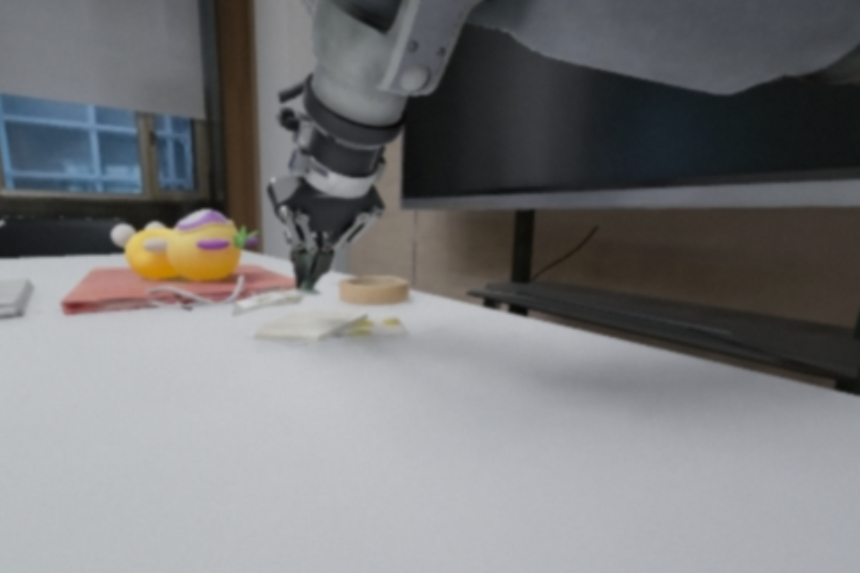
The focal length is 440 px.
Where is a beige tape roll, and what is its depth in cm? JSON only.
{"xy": [350, 287], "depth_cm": 58.4}
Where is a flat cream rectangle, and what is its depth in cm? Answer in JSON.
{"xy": [298, 327], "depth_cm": 41.5}
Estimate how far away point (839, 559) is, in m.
0.16
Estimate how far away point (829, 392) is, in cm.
31.4
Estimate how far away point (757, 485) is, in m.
0.20
